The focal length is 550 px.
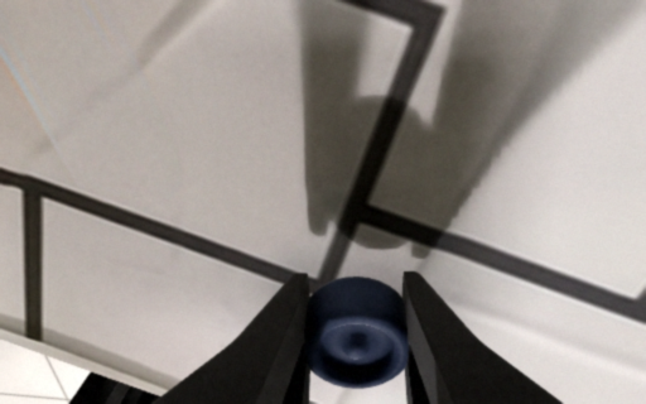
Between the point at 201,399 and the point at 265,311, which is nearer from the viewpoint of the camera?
the point at 201,399

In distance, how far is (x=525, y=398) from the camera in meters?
0.06

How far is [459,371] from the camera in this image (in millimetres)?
70

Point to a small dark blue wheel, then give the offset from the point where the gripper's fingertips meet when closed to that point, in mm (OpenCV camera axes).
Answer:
(350, 337), offset (-2, 6, -12)

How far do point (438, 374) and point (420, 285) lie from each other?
3.1 centimetres

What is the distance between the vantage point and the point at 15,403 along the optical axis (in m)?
1.39

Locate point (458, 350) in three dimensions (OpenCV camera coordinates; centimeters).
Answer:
(1.9, 2.0, 7.6)

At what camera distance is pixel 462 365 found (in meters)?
0.07

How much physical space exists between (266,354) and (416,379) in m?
0.04

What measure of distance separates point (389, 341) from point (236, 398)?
0.154ft

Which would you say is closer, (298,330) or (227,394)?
(227,394)

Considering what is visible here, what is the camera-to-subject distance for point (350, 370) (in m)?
0.11

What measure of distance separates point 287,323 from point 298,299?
1.1 centimetres

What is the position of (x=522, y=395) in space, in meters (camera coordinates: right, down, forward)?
(0.023, 0.022, 0.064)

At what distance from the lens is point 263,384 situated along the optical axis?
6.9 cm

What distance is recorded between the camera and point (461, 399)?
6.4 cm

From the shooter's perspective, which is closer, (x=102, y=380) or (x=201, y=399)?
(x=201, y=399)

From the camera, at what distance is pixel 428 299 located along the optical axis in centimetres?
9.5
